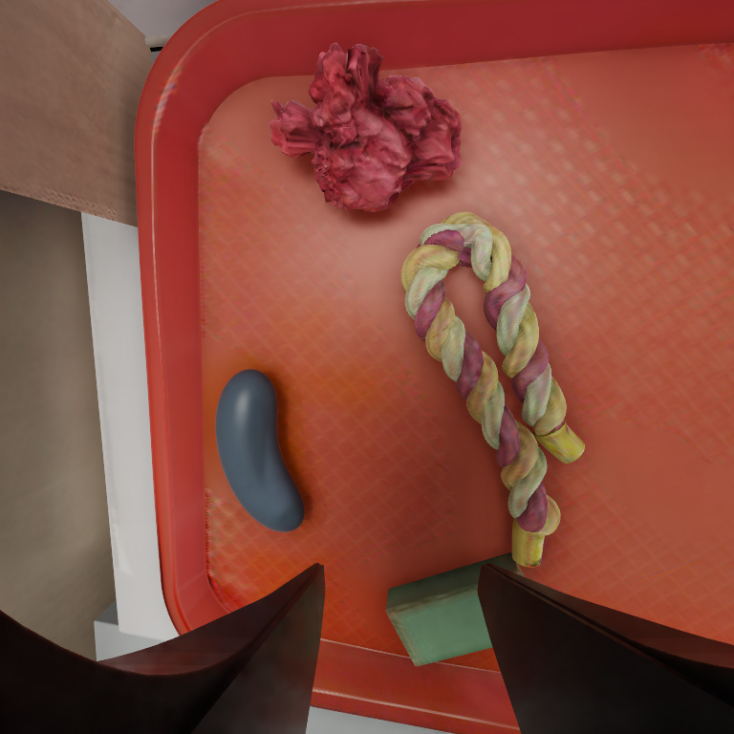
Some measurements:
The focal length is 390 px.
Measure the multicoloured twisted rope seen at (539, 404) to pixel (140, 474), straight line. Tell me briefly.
Somewhere around 7.7 in.

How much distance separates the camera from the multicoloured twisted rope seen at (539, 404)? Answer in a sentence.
It's roughly 5.8 in from the lens.

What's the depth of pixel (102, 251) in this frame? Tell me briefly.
About 7.3 in.

